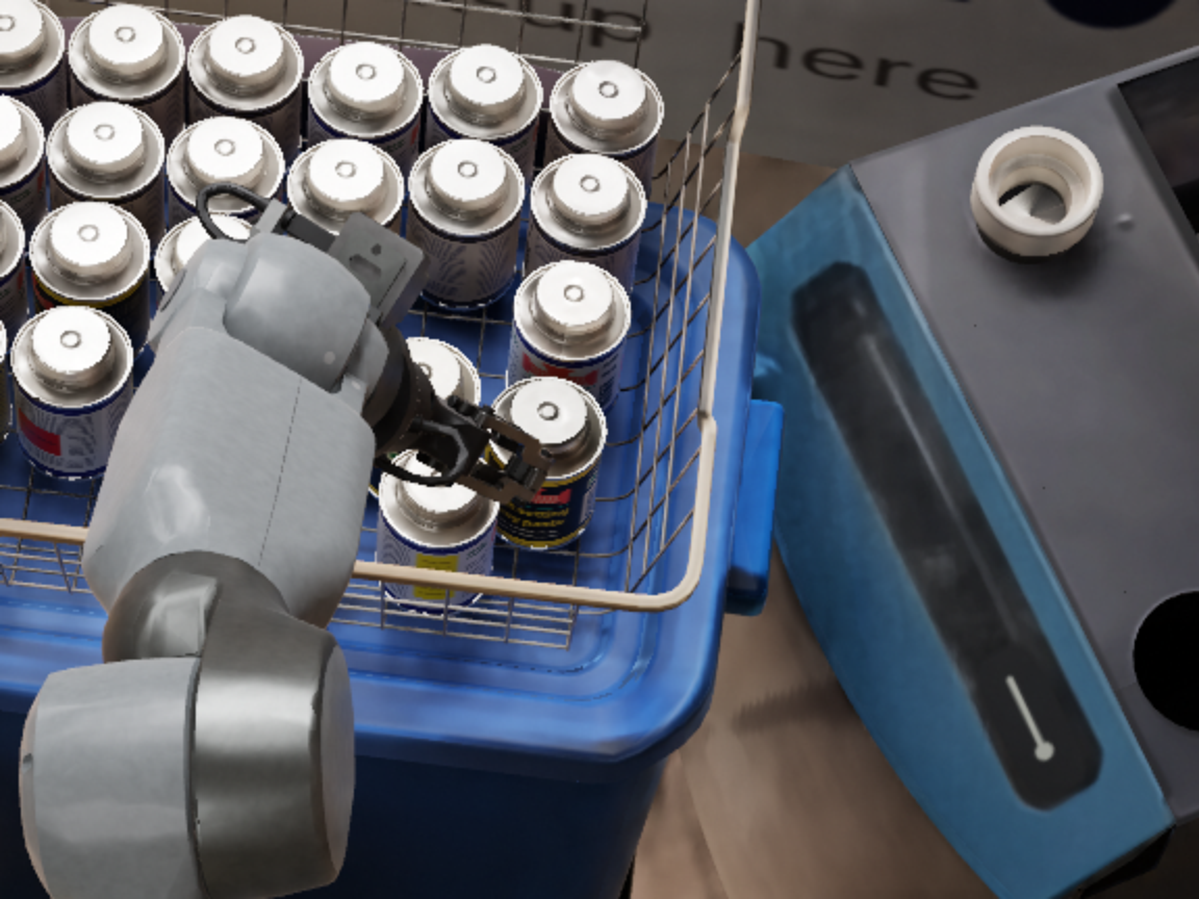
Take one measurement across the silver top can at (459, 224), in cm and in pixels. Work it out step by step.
Actual size: about 6.5 cm
Edge pixels: (408, 222), (520, 227)
Apparent size = sqrt((520 - 408)^2 + (227 - 222)^2) = 112 px
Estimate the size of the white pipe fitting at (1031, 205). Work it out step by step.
Actual size: about 8.4 cm
Edge pixels: (1013, 262), (1057, 129)
Apparent size = sqrt((1057 - 1013)^2 + (262 - 129)^2) = 140 px
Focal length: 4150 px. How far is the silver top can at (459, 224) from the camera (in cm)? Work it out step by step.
Distance from the camera = focal length * actual size / apparent size = 4150 * 6.5 / 112 = 240.8 cm
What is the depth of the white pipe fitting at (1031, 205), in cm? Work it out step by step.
Distance from the camera = focal length * actual size / apparent size = 4150 * 8.4 / 140 = 249.0 cm
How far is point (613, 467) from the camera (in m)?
2.42
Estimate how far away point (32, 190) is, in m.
2.37
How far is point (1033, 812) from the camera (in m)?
2.41
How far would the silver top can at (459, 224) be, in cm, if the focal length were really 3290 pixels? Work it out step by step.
Distance from the camera = focal length * actual size / apparent size = 3290 * 6.5 / 112 = 190.9 cm
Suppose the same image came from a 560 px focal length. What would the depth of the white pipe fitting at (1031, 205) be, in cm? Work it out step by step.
Distance from the camera = focal length * actual size / apparent size = 560 * 8.4 / 140 = 33.6 cm
